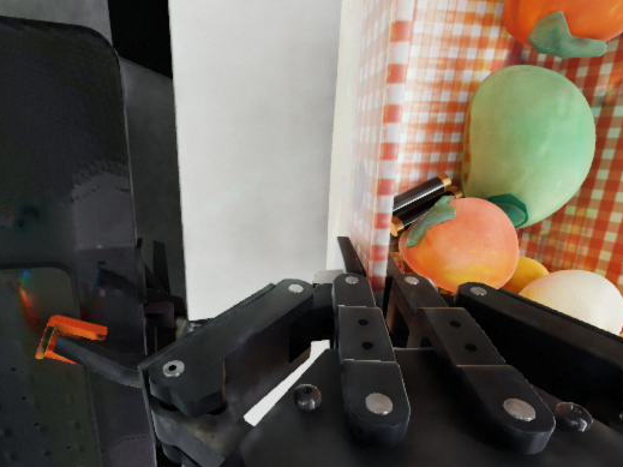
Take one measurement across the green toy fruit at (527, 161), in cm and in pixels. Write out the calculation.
True span ≈ 7.7 cm
Endpoints: (522, 228), (535, 66)
Span in the image = sqrt((535 - 522)^2 + (228 - 66)^2) = 163 px
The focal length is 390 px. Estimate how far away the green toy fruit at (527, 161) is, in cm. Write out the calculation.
Depth = focal length * true span / span in the image = 390 * 7.7 / 163 = 18.4 cm
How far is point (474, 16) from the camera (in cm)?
20.4
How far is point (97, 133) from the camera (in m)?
0.262
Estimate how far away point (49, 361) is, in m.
0.298
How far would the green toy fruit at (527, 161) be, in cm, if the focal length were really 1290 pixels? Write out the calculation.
Depth = focal length * true span / span in the image = 1290 * 7.7 / 163 = 60.9 cm
